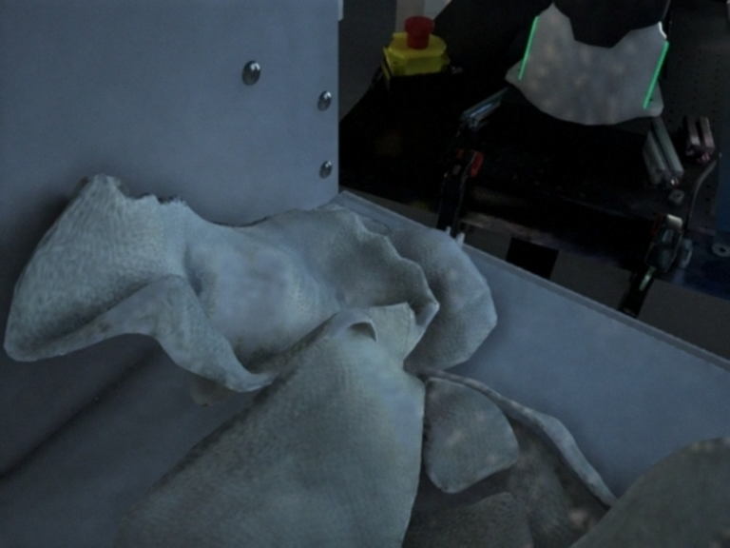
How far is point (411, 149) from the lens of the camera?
2.406 feet

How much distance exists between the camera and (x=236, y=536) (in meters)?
0.113

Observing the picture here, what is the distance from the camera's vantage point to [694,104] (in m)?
0.796

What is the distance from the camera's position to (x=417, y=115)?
78.9cm

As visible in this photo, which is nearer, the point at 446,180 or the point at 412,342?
the point at 412,342

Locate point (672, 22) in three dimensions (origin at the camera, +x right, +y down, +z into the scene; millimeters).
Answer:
(520, -425, 1011)

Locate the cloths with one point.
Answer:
(314, 273)

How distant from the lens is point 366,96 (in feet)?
2.697

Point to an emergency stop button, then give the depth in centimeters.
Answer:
(407, 54), 79.0 centimeters

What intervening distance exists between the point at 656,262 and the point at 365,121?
394 mm

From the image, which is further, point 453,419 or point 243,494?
point 453,419

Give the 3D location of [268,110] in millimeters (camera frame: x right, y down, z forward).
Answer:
(-33, -57, 207)

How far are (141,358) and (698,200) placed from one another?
0.636 m

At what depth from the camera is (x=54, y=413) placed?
0.183 meters

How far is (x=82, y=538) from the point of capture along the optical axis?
0.539ft

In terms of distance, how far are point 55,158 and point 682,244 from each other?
0.624m

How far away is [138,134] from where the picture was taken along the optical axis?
0.164 meters

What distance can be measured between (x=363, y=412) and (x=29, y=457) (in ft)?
0.359

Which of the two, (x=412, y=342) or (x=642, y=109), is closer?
(x=412, y=342)
